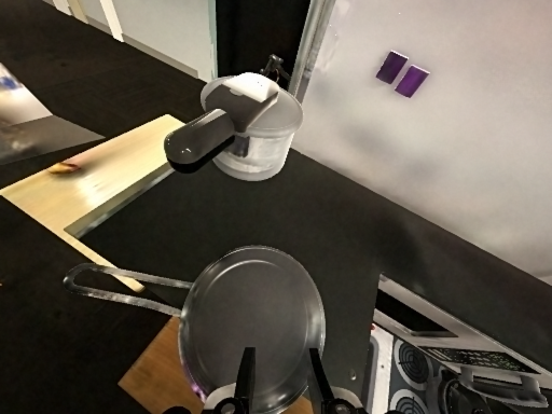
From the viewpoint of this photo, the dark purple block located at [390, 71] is 39 centimeters away.
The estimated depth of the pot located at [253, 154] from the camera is 22 centimeters.
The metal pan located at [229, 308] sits 17 centimeters from the camera.
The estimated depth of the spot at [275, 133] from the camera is 20 centimeters.
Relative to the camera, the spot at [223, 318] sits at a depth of 17 centimeters.
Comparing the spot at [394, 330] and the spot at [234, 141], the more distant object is the spot at [394, 330].
